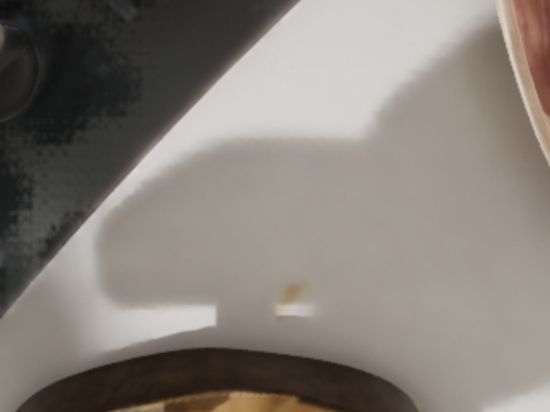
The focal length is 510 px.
range to the point at column 532, row 36 ... 16 cm
range delta the point at column 106, row 14 minus the point at column 5, row 51 ... 3 cm
camera depth of the point at column 7, row 167 ... 17 cm
Euclidean distance the point at column 5, row 51 to the point at column 75, row 144 ... 5 cm
dist the point at column 94, row 139 to the point at column 532, row 36 ... 16 cm
